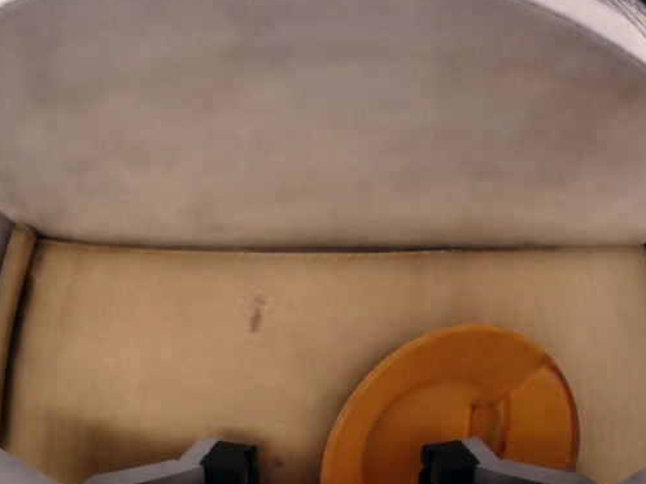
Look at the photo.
### camera distance: the surface at (x=284, y=362) less than the surface at (x=374, y=56)?
No

### Along the viewing direction, how far away is the surface at (x=497, y=274), in centimetres? Reply in plain English.
The distance between the lens and the surface at (x=497, y=274) is 12.1 cm.

### I need to know: is the surface at (x=53, y=286) nearer the camera than the surface at (x=380, y=113) is?
No

### what is distance of the surface at (x=302, y=463) to the camera
I need it in centimetres. Reply in plain English.
From where the picture was taken, the surface at (x=302, y=463) is about 8.8 cm away.

### What is the true 3D distance from the surface at (x=602, y=164) to the surface at (x=284, y=362), in centimetres? Reply in plain English.
The 3D distance between the surface at (x=602, y=164) and the surface at (x=284, y=362) comes to 11.5 cm.

### Say the depth of the surface at (x=602, y=164). I need it in centimetres. Reply in plain English.
The estimated depth of the surface at (x=602, y=164) from the camera is 7.0 cm.

